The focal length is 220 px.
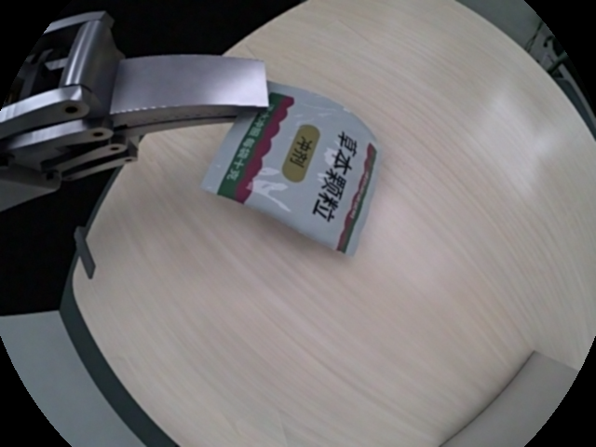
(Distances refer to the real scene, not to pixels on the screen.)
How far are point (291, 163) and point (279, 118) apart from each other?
20 mm

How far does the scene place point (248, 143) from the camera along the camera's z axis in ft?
0.238

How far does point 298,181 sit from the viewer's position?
0.233ft

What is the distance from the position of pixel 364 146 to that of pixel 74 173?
0.143 metres

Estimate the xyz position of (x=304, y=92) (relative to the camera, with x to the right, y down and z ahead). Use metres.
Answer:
(0.003, -0.055, 0.080)

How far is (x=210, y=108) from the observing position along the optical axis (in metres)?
0.065

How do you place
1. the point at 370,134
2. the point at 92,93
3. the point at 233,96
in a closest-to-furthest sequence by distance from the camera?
the point at 92,93 < the point at 233,96 < the point at 370,134

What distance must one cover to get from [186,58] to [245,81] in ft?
0.082

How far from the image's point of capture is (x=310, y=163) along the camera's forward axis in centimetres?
7.3

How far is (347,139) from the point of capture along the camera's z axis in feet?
0.256

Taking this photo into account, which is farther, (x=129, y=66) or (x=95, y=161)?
(x=95, y=161)

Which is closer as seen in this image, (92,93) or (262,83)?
(92,93)

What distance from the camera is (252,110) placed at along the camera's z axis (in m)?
0.073

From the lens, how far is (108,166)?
0.256 ft

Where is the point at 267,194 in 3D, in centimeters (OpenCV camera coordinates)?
(-1.0, -0.9, 6.9)

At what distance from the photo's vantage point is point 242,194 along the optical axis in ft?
0.226

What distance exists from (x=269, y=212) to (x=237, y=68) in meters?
0.057

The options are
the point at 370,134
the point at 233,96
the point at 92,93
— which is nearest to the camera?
the point at 92,93

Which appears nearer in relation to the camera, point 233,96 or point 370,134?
point 233,96

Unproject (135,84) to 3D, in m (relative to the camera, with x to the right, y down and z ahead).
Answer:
(-0.054, -0.046, 0.048)

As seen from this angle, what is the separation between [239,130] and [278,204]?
0.033 metres

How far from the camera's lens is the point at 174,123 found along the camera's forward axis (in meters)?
0.069
